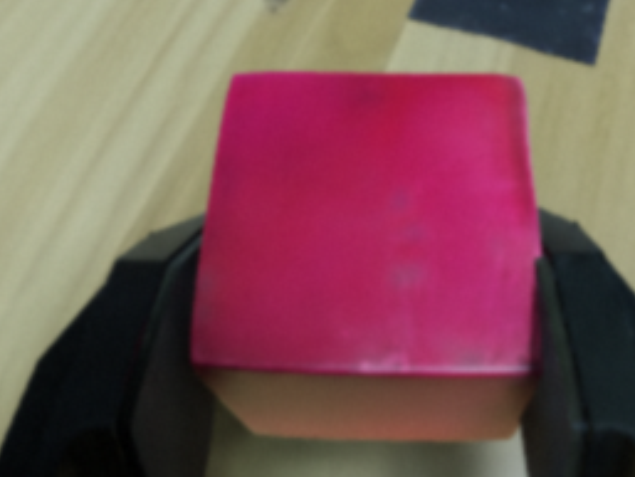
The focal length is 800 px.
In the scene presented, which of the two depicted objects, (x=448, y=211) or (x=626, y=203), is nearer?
(x=448, y=211)

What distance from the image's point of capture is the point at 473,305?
8.6 centimetres

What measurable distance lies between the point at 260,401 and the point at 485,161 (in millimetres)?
40

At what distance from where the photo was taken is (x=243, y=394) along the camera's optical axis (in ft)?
0.316

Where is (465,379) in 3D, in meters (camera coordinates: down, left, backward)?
(0.015, -0.015, -0.084)

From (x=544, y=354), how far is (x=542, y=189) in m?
0.097

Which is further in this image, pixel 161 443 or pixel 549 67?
pixel 549 67

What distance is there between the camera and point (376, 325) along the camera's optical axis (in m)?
0.086

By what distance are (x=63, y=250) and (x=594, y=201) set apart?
119 mm

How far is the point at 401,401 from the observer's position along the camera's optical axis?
0.095 m

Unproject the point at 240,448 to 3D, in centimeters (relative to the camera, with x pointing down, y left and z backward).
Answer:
(4.1, 1.6, -15.5)

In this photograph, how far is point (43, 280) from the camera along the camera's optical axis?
6.88 inches

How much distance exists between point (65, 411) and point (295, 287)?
0.029 metres

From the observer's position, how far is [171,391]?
86mm

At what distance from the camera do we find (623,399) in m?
0.067

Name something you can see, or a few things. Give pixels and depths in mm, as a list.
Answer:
- red block (315, 285): 89 mm

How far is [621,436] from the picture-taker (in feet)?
0.211
